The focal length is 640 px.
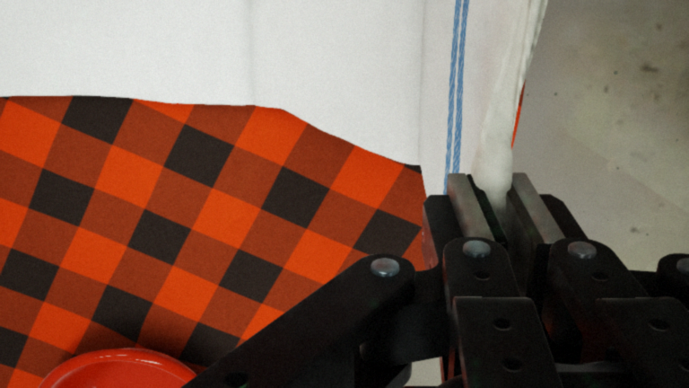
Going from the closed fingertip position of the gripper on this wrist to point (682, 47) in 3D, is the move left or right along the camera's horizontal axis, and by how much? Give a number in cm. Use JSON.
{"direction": "right", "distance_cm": 59.9}

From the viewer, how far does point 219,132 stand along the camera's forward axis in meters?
0.48

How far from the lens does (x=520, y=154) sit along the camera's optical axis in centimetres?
129.0

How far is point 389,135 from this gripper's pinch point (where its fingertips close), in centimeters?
19.2

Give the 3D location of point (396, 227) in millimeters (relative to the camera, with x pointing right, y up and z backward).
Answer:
(42, -27, -512)

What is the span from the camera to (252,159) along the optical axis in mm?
488

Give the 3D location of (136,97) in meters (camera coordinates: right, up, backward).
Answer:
(-0.151, 0.070, -0.463)

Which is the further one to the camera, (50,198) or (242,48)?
(50,198)

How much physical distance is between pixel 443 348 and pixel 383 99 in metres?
0.24

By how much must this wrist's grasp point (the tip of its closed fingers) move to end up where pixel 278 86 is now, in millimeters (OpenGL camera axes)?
(-82, 77, -262)

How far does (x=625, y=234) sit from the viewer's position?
1.37m

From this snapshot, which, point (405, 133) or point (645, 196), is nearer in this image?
point (405, 133)

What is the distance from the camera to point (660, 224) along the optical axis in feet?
4.46

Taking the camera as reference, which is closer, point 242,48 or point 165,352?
point 242,48

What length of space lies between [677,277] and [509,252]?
0.138 ft

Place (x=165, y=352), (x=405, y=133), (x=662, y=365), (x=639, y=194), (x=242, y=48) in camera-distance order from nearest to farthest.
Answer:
(x=662, y=365)
(x=405, y=133)
(x=242, y=48)
(x=165, y=352)
(x=639, y=194)

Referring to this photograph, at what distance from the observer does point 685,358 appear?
0.290 ft

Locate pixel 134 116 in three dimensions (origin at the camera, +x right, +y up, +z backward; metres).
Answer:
(-0.156, 0.057, -0.473)

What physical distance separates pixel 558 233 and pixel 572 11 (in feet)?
3.80

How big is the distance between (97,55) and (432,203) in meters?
0.36

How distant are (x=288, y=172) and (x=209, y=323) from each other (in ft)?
0.52

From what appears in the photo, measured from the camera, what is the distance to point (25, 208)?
0.50 meters

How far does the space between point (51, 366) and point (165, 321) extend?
0.386ft

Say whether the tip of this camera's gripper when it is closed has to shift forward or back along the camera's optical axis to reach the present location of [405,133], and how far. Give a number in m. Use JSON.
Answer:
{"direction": "forward", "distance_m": 0.178}

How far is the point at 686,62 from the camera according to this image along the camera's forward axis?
1216mm

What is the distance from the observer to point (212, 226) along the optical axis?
51.1 cm

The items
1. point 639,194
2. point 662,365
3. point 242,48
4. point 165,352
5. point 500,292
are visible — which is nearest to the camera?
point 662,365
